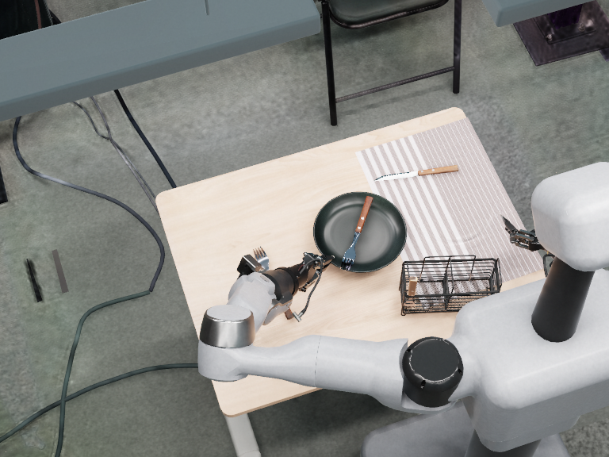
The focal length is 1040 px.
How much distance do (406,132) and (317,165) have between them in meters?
0.242

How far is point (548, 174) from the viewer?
3244 millimetres

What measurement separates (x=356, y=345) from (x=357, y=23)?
153.4 centimetres

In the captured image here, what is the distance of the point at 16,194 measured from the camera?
324.4 centimetres

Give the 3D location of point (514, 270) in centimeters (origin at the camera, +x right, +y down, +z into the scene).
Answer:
(48.1, 9.5, 240.4)

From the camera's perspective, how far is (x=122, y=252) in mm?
3133

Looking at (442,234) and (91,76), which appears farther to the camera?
(442,234)

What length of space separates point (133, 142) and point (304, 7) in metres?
2.543

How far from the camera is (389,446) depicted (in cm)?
255.5

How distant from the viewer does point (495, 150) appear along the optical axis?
129.61 inches

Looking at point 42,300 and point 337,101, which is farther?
point 337,101

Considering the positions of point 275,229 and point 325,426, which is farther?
point 325,426

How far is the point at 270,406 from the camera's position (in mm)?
2879

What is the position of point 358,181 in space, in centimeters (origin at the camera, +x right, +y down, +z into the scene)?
(13.0, -11.4, 253.5)

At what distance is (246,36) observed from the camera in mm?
841

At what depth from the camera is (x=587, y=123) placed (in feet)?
10.948

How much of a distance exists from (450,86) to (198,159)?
857mm
